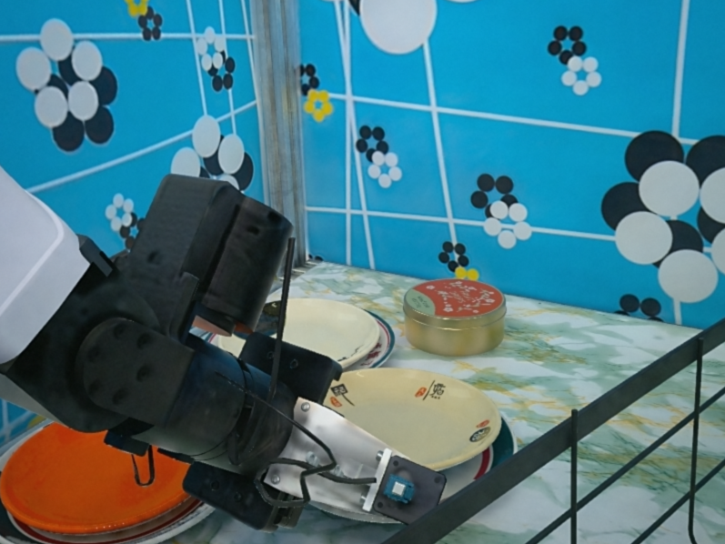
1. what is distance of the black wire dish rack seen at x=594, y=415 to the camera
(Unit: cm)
35cm.
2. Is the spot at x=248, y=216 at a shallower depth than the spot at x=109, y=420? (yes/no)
No.
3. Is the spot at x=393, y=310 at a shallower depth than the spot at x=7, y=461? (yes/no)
No.
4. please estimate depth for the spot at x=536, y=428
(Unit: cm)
61cm.
